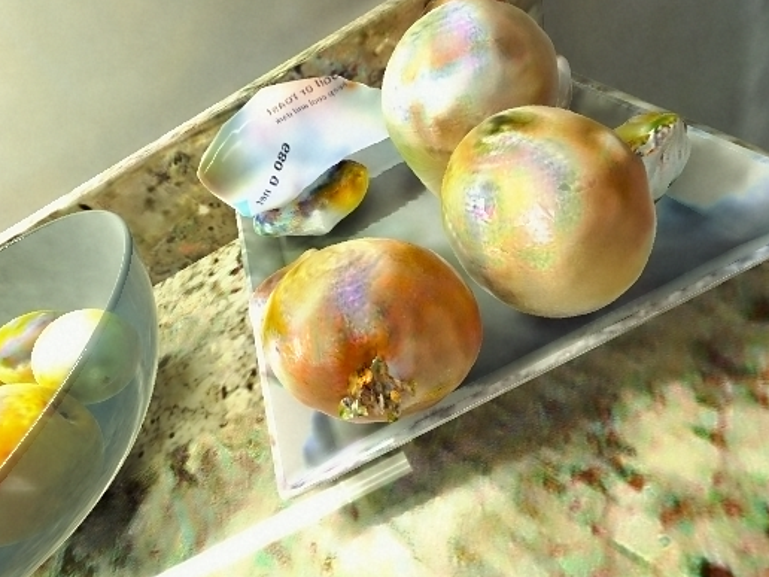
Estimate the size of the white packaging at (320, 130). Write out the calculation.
True size ≈ 12.2 cm
Edge pixels: (245, 215), (363, 84)
Size in the image = √((363 - 245)² + (215 - 84)²) = 176 px
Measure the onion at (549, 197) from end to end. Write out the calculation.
True size ≈ 8.2 cm
Edge pixels: (549, 107), (549, 317)
Size in the image = 317 - 107 = 210 px
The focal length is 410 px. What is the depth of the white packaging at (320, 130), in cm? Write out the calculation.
Depth = focal length · true size / size in the image = 410 · 12.2 / 176 = 28.4 cm
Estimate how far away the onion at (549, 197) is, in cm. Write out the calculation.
Depth = focal length · true size / size in the image = 410 · 8.2 / 210 = 16.0 cm
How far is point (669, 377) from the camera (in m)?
0.18
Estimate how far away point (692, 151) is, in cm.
21.4
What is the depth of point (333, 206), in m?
0.30
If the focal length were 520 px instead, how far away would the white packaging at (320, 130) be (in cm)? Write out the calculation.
Depth = focal length · true size / size in the image = 520 · 12.2 / 176 = 36.0 cm
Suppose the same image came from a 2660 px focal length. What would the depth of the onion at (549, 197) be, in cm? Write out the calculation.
Depth = focal length · true size / size in the image = 2660 · 8.2 / 210 = 103.9 cm
